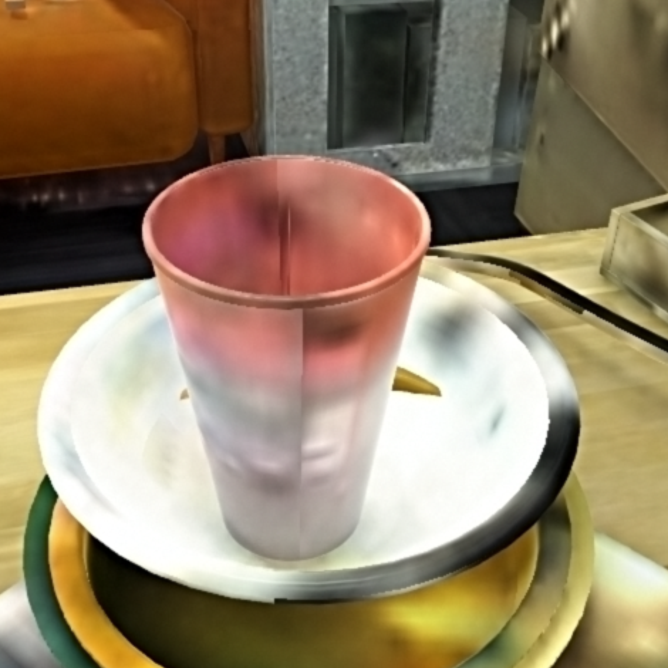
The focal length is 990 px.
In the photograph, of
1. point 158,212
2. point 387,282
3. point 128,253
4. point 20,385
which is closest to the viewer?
point 387,282

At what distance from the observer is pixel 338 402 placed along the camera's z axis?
28.7 cm

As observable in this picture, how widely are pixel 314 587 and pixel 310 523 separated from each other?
0.06m

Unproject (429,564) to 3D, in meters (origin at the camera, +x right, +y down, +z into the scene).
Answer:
(0.026, 0.063, 0.267)

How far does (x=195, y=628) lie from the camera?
1.055ft

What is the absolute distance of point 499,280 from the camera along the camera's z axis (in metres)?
0.55

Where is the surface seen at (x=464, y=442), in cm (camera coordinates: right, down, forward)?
(4.8, 4.0, 36.2)

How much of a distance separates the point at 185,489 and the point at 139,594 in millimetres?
40

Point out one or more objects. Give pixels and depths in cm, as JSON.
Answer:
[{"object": "red cup", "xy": [270, 287], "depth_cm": 34.1}]

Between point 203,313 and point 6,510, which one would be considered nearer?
point 203,313

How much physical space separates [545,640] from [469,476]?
2.66 inches

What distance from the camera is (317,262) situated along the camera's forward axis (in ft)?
1.10

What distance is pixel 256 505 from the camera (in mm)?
319

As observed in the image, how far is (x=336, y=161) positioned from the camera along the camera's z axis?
0.32 meters

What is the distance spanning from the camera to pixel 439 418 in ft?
1.23

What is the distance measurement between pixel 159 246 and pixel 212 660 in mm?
130

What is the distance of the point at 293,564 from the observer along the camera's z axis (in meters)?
0.34

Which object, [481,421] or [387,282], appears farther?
[481,421]
